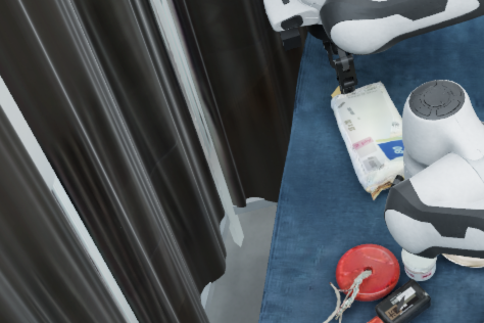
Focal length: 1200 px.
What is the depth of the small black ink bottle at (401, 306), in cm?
181.2
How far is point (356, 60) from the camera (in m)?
2.050
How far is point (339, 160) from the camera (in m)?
1.954
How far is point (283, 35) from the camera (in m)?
1.663
